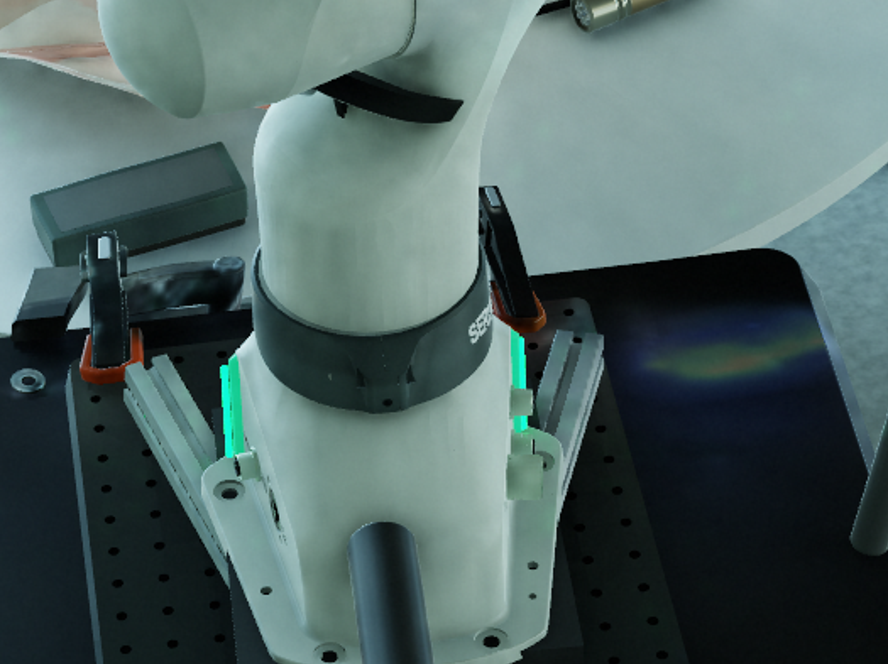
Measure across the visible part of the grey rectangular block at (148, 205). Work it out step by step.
Actual span: about 12.8 cm
Endpoints: (39, 237), (243, 179)
Apparent span = sqrt((243 - 39)^2 + (237 - 179)^2) = 212 px
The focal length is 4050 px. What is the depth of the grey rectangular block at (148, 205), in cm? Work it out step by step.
Depth = focal length * actual span / apparent span = 4050 * 12.8 / 212 = 244.5 cm
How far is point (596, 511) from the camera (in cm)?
211.3
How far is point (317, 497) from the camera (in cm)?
199.0
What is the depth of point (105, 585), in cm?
210.9
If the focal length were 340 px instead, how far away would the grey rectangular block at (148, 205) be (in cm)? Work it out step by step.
Depth = focal length * actual span / apparent span = 340 * 12.8 / 212 = 20.5 cm
